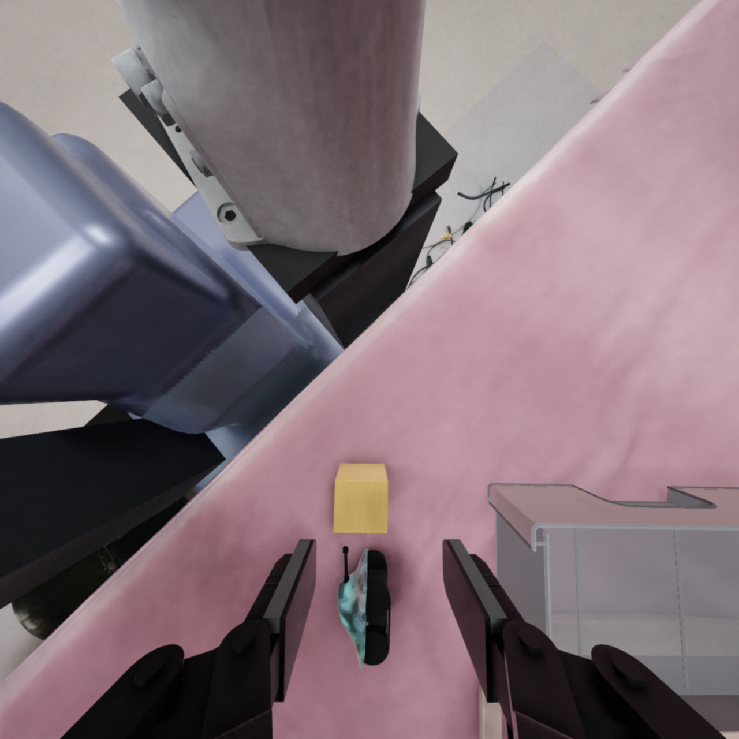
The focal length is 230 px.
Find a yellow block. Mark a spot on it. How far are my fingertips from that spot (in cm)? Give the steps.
Where the fingertips would meet: at (379, 564), depth ≈ 10.0 cm
Yellow block: at (355, 493), depth ≈ 14.9 cm
Ahead = object depth - fingertip depth = 14.9 - 10.0 = 4.9 cm
Right of the fingertips ≈ -1.3 cm
Down from the fingertips ≈ -0.4 cm
Total distance = √(ahead² + right² + down²) = √(4.9² + (-1.3)² + (-0.4)²) = 5.1 cm
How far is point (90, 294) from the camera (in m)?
0.194
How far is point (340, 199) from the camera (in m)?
0.137
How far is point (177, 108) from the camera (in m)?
0.097
